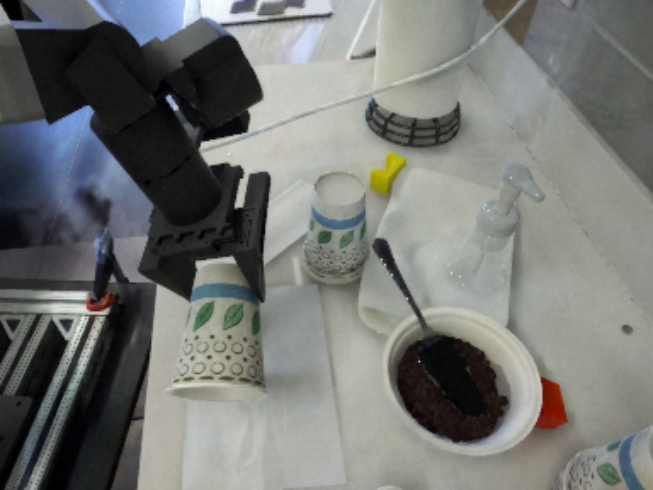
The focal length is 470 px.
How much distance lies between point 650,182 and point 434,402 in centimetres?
37.6

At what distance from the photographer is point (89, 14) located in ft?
0.879

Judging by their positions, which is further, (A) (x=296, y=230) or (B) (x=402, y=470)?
(A) (x=296, y=230)

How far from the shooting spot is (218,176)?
428 millimetres

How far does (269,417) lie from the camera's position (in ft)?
1.584

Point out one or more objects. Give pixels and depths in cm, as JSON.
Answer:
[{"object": "white bowl", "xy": [453, 320], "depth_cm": 51.9}, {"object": "yellow arch block", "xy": [391, 170], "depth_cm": 70.6}, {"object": "black paper towel holder", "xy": [383, 126], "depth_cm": 79.5}]

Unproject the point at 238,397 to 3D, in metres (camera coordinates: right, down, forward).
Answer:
(-0.085, 0.146, 0.451)

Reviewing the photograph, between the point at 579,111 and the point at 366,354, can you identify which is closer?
the point at 366,354

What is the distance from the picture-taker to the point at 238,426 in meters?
0.479

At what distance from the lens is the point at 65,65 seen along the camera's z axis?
0.875 ft

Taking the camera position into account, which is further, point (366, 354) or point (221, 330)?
point (366, 354)

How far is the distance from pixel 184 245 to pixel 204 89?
0.426 ft

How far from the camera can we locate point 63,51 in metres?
0.262

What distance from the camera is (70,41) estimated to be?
260 mm

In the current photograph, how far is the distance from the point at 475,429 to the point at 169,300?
38.1 centimetres

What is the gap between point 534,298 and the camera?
601mm

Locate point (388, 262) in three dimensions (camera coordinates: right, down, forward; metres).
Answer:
(0.069, 0.020, 0.526)

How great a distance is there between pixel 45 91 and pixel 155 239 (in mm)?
157
